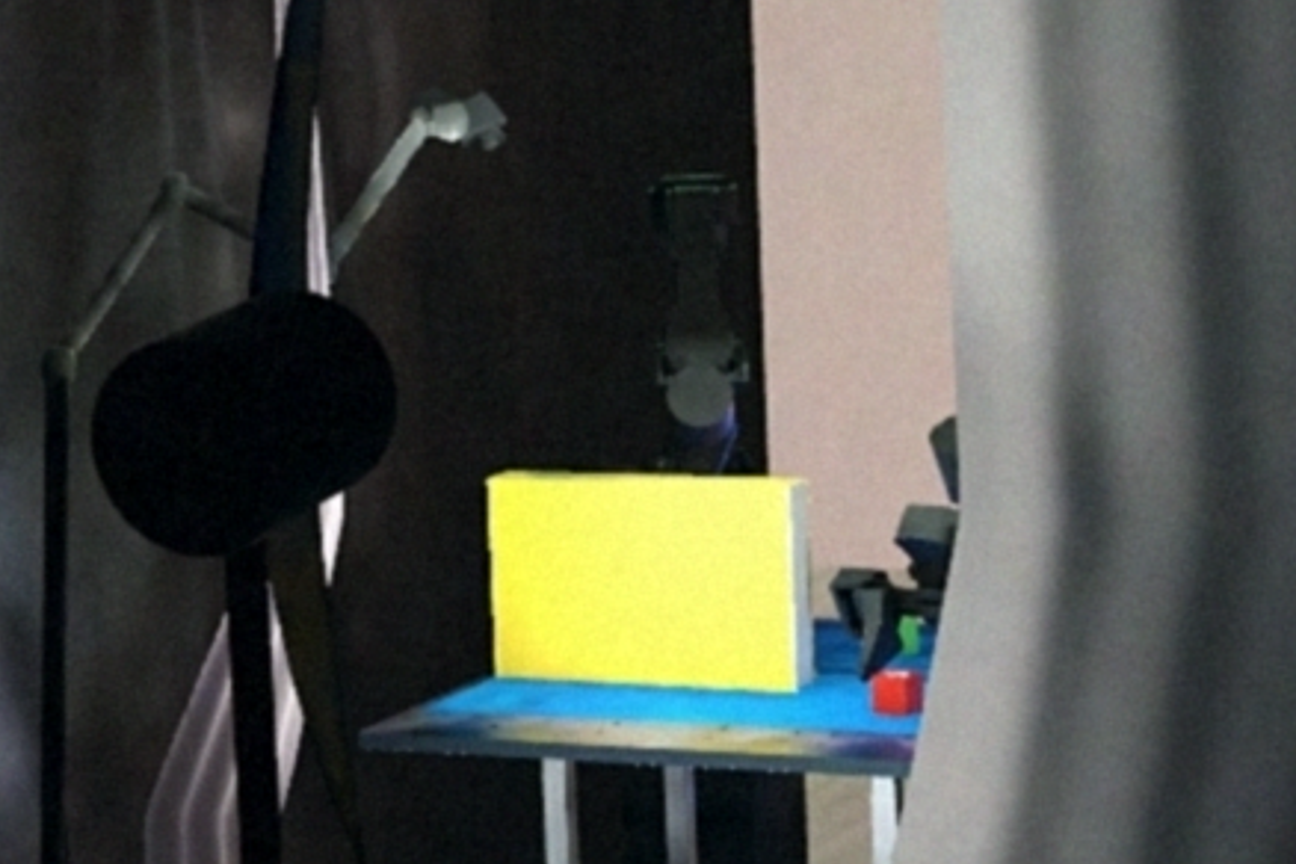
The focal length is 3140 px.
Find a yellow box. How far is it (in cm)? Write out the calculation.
Position in the image: (664, 581)
Opposite edges: (648, 682), (653, 476)
Size in the image = sqrt((653 - 648)**2 + (682 - 476)**2) = 206 px
True size ~ 17.0 cm
Distance from the camera = focal length * true size / size in the image = 3140 * 17.0 / 206 = 259.1 cm
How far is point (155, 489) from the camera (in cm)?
171.5
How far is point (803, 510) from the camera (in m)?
2.524
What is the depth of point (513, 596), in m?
2.599
